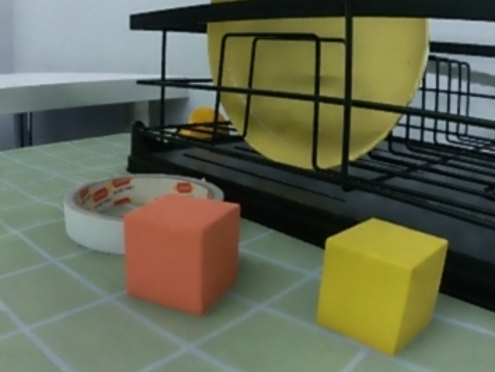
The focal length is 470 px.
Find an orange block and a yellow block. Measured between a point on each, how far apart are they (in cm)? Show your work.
Orange block: at (181, 271), depth ~ 17.1 cm
Yellow block: at (384, 284), depth ~ 14.0 cm
Gap across the image ~ 6.7 cm
Depth gap = 17.1 - 14.0 = 3.1 cm
Total distance = sqrt(gap across the image**2 + depth gap**2) = sqrt(6.7**2 + 3.1**2) = 7.4 cm
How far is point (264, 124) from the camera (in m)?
0.35
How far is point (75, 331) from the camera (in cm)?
16.0
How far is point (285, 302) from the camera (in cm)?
18.3
